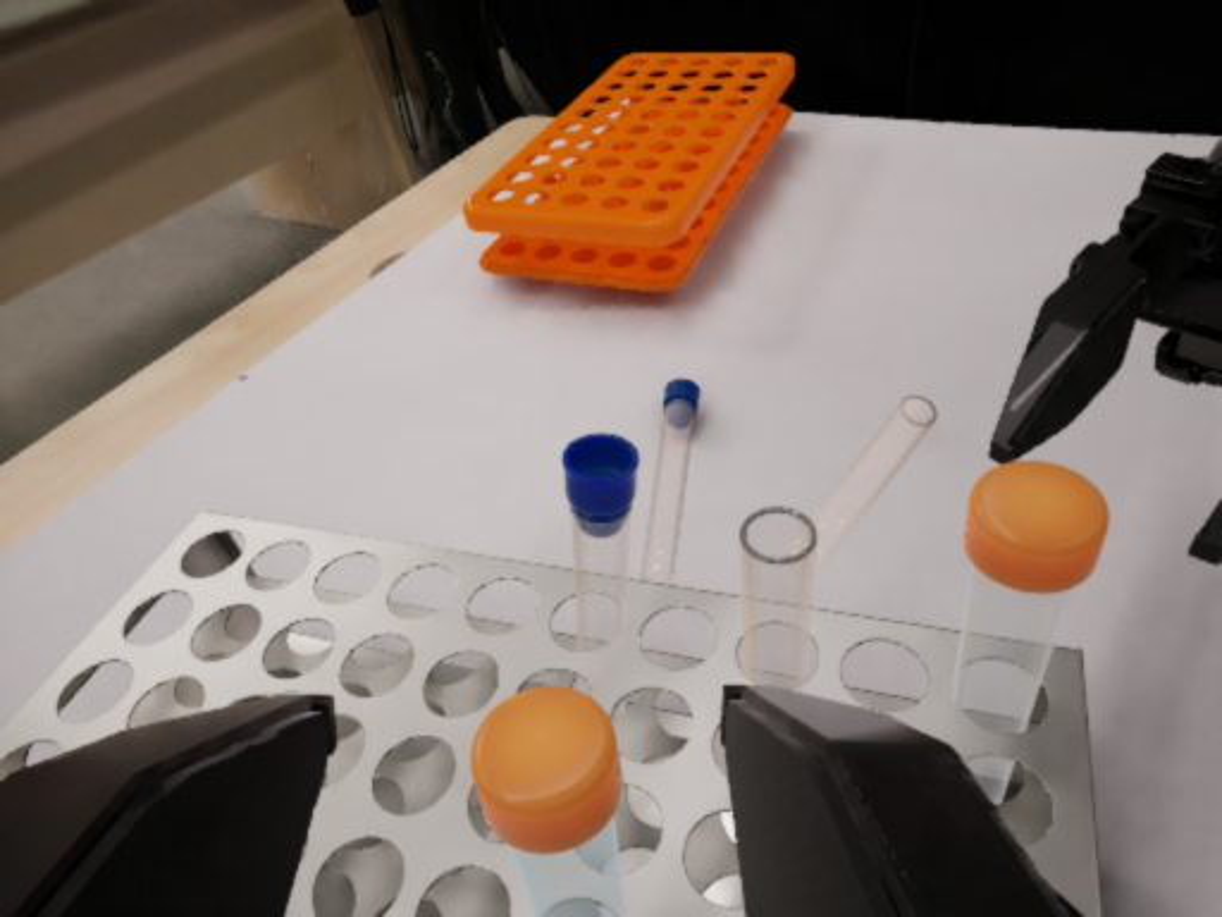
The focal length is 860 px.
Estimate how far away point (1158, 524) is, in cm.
29.8
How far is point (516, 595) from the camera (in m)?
0.318
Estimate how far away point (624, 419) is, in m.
0.386
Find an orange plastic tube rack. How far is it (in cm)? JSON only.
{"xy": [569, 232], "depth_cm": 43.2}
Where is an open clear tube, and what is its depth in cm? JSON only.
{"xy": [869, 464], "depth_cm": 32.0}
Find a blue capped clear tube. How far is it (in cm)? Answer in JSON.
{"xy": [605, 555], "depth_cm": 18.9}
